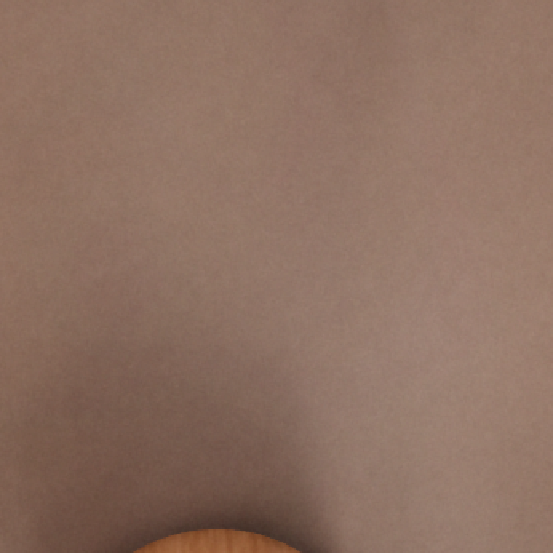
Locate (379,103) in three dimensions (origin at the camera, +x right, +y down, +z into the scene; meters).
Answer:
(0.025, -0.042, 0.301)

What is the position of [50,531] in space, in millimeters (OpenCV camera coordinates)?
(-60, 67, 317)

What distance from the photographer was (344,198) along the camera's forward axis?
305mm

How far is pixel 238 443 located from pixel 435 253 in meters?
0.07

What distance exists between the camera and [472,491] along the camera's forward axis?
32.3cm

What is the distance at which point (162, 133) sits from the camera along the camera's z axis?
0.30m

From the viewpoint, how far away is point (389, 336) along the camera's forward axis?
313 millimetres

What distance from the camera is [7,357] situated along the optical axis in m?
0.31

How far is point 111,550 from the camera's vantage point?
1.048 feet

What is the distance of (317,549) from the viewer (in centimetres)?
32.4

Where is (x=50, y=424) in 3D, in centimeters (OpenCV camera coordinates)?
(-5.8, 3.8, 31.1)

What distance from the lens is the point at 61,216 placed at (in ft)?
0.99

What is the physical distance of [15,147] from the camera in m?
0.30
